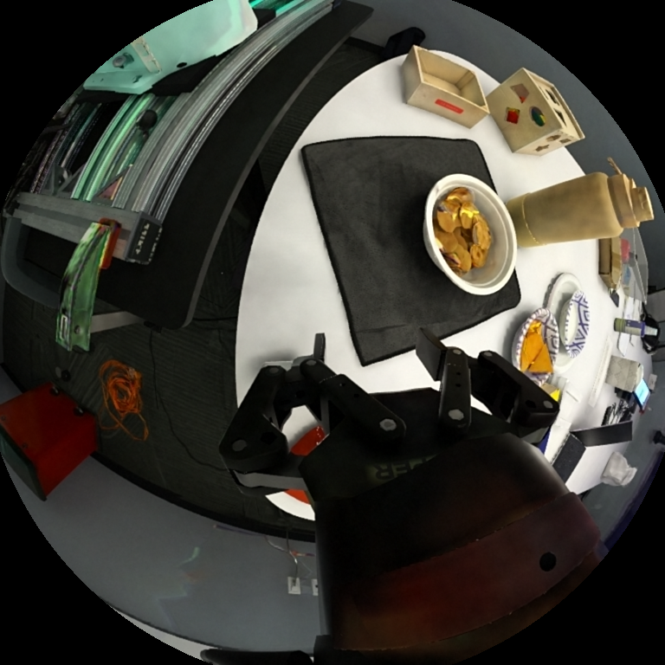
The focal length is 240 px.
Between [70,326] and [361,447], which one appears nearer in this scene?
[361,447]

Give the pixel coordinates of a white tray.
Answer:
(564,397)

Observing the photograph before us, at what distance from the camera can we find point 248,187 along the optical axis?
18.67 inches

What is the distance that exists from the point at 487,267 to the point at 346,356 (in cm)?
23.5

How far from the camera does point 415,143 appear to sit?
271mm

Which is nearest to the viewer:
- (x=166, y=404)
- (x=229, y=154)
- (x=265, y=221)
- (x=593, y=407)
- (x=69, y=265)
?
(x=69, y=265)

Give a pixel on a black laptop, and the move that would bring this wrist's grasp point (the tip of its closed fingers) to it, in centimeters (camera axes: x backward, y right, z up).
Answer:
(563, 462), offset (-29.6, 75.3, -43.6)

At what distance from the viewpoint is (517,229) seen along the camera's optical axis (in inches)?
11.46

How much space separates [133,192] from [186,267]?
87mm

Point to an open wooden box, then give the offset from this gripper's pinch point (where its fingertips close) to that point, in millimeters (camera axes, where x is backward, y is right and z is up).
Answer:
(444,87), offset (-85, 187, 471)

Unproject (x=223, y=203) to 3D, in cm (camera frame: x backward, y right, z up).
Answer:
(-17.3, -9.3, 11.0)

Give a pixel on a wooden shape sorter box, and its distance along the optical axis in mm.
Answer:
(530,140), 242 mm

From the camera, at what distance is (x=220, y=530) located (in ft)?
3.275

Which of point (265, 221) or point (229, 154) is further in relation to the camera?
point (265, 221)

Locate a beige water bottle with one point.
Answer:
(537,221)

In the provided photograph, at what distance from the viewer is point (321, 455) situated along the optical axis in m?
0.071

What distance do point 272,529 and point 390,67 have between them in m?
2.040

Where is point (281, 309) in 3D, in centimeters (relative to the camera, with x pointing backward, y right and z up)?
(-28.7, -6.1, 2.7)

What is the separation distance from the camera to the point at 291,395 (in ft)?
0.377

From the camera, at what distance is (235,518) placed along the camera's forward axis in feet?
3.726

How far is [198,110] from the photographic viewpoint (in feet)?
0.394

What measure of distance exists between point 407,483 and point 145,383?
52.56 inches

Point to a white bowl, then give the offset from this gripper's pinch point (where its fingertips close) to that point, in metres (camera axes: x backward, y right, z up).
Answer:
(506,255), offset (-0.090, 0.212, 0.110)
